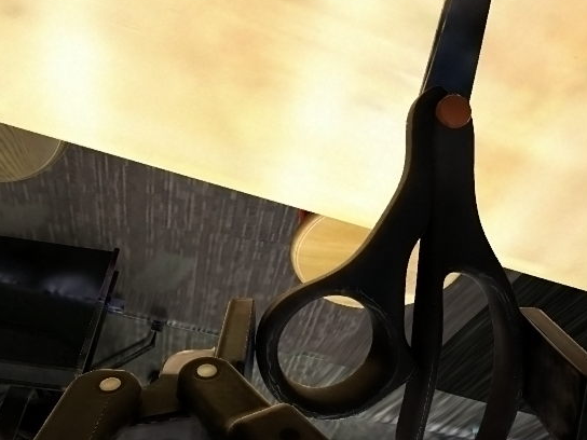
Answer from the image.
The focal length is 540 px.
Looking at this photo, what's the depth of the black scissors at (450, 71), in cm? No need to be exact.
Around 15cm
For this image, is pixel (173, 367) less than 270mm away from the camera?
Yes
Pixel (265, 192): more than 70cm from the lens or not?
No
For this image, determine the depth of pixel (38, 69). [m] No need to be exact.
Around 0.40m
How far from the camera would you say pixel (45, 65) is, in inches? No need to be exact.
Around 16in
